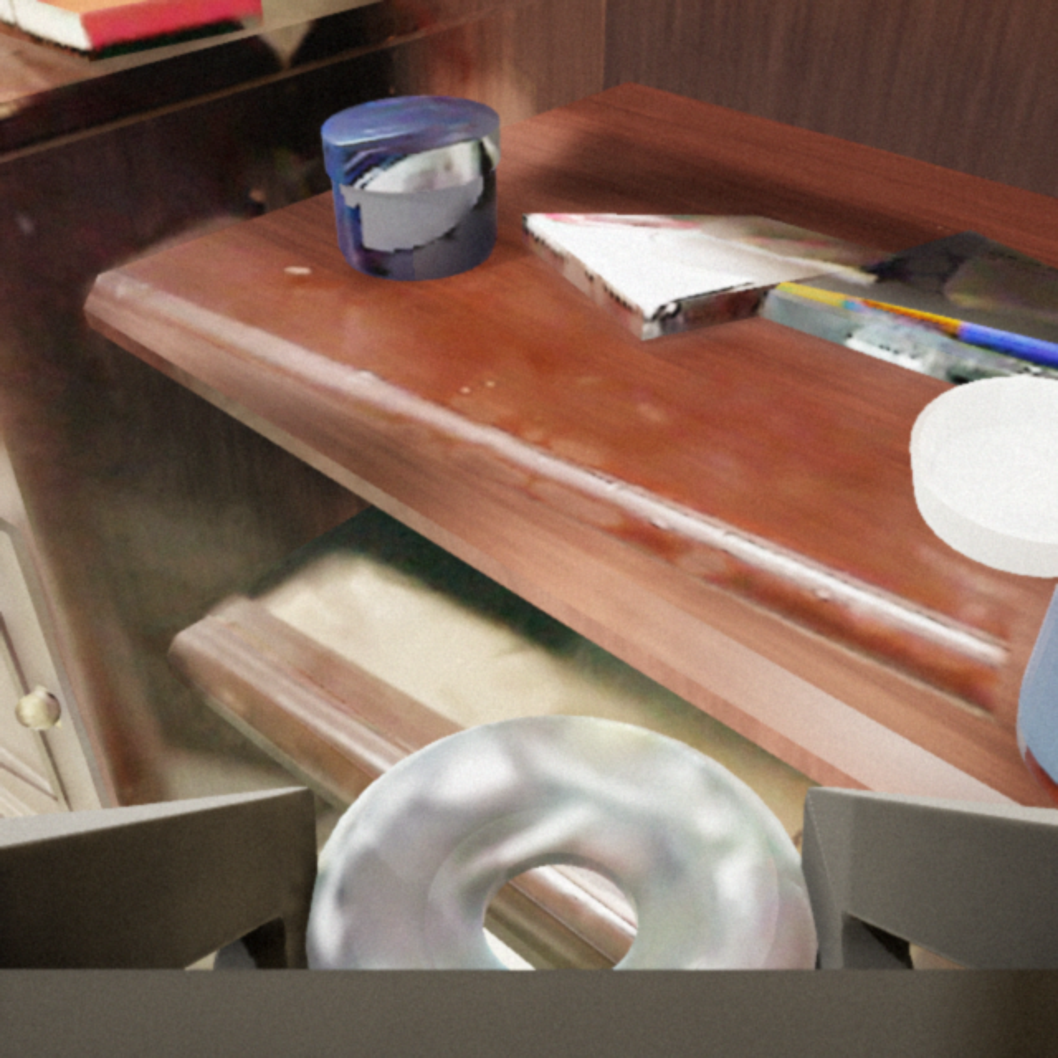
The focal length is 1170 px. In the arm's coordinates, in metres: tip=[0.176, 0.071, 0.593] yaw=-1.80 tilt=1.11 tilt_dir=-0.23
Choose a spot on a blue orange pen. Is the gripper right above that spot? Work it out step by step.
Blue orange pen: pixel (977, 333)
Going straight down, the gripper lands: below the image
Error right in the image ≈ 0.165 m
Error up in the image ≈ 0.319 m
Image right, in the arm's axes = (cos(yaw), sin(yaw)) = (cos(-1.80), sin(-1.80)) = (-0.227, -0.974)
Image up, in the arm's axes = (-sin(yaw), cos(yaw)) = (0.974, -0.227)
Move = error right * image right + error up * image up = 0.165 * (-0.227, -0.974) + 0.319 * (0.974, -0.227) = (0.273, -0.233) m
New position = tip + move = (0.176, 0.071) + (0.273, -0.233) = (0.449, -0.162) m
Distance to move = sqrt(0.273^2 + (-0.233)^2) = 0.359 m
Lined up (within 0.02 m)? 0.359 >= 0.02, so no
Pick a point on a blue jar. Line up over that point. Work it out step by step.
Blue jar: pixel (433, 202)
Going straight down, the gripper lands: below the image
Error right in the image ≈ -0.041 m
Error up in the image ≈ 0.399 m
Image right, in the arm's axes = (cos(yaw), sin(yaw)) = (cos(-1.80), sin(-1.80)) = (-0.227, -0.974)
Image up, in the arm's axes = (-sin(yaw), cos(yaw)) = (0.974, -0.227)
Move = error right * image right + error up * image up = -0.041 * (-0.227, -0.974) + 0.399 * (0.974, -0.227) = (0.398, -0.051) m
New position = tip + move = (0.176, 0.071) + (0.398, -0.051) = (0.574, 0.020) m
Distance to move = sqrt(0.398^2 + (-0.051)^2) = 0.401 m
Lined up already (within 0.02 m)? 0.401 >= 0.02, so no
